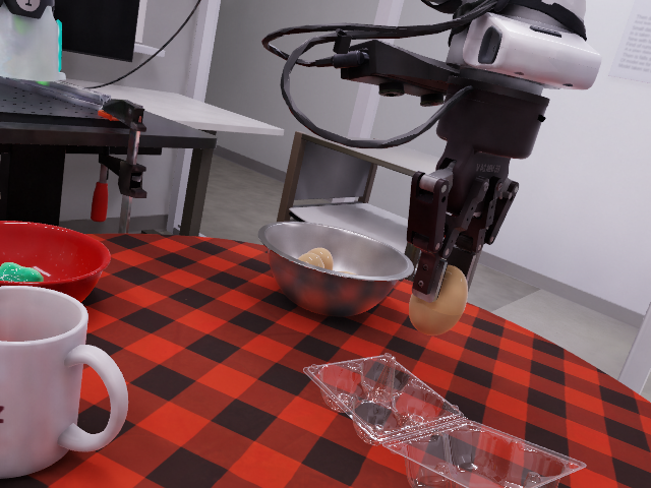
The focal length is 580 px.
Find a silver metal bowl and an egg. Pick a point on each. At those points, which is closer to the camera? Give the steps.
Silver metal bowl: at (368, 292), depth ≈ 67.0 cm
Egg: at (450, 293), depth ≈ 46.4 cm
Comparison: 46.4 < 67.0
Closer: egg
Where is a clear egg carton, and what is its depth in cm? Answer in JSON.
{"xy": [427, 418], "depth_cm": 48.5}
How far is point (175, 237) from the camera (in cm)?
85.5
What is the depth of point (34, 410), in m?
0.353
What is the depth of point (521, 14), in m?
0.385
